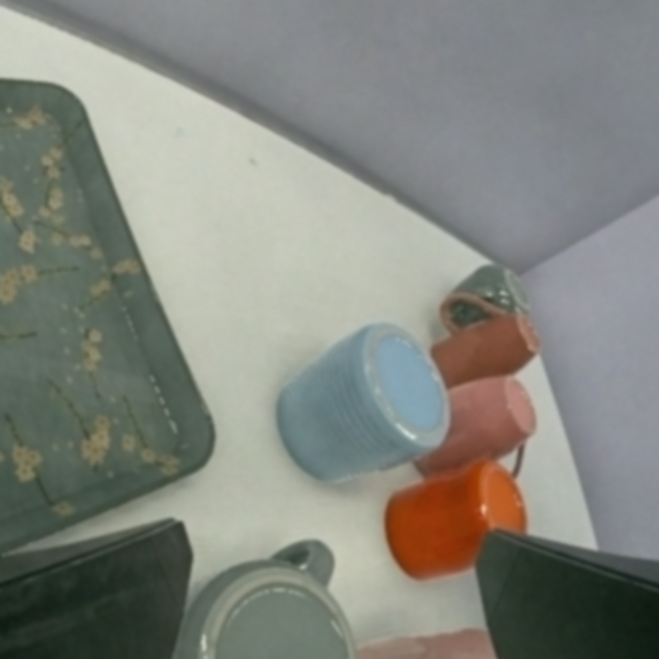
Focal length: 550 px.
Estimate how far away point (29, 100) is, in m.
0.34
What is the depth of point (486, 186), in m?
0.75
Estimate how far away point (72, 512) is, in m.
0.24
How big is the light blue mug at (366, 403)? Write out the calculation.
Real span ≈ 12.5 cm
Opposite edges: (284, 445), (437, 368)
Apparent span = √((437 - 284)² + (445 - 368)²) = 171 px
